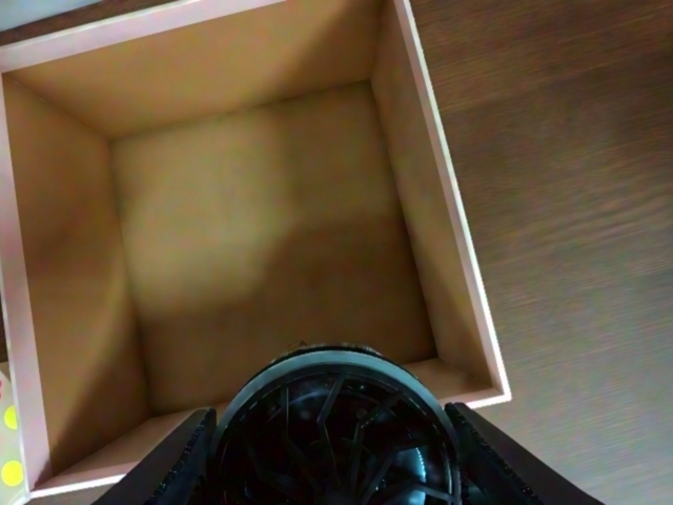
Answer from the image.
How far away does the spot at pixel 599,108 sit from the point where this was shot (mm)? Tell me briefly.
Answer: That's 273 millimetres.
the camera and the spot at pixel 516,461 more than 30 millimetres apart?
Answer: yep
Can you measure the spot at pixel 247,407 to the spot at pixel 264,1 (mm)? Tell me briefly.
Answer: ~174 millimetres
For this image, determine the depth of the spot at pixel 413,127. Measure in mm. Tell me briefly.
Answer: Depth: 199 millimetres.
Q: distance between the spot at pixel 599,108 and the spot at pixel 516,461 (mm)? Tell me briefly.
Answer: Roughly 275 millimetres in a straight line.
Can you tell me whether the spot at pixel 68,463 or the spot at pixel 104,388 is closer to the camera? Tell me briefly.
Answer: That would be the spot at pixel 68,463.
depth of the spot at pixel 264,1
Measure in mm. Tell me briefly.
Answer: 184 millimetres from the camera.
